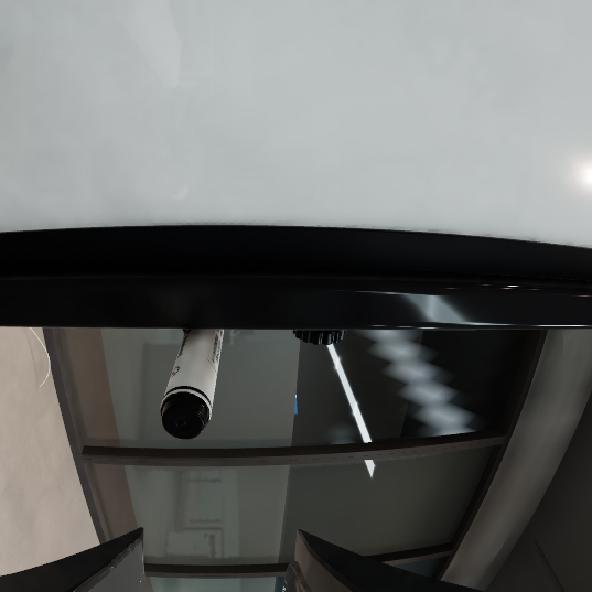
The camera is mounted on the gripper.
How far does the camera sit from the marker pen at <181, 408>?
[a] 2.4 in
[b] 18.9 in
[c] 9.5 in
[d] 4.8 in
d
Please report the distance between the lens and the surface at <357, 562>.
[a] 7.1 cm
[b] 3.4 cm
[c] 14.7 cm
a
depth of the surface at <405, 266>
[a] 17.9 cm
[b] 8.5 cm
a
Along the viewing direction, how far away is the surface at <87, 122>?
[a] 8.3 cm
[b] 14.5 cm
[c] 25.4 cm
b
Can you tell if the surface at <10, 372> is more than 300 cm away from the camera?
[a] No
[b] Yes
a
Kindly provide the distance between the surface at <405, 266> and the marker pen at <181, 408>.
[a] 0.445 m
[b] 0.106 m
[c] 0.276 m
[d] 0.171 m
b
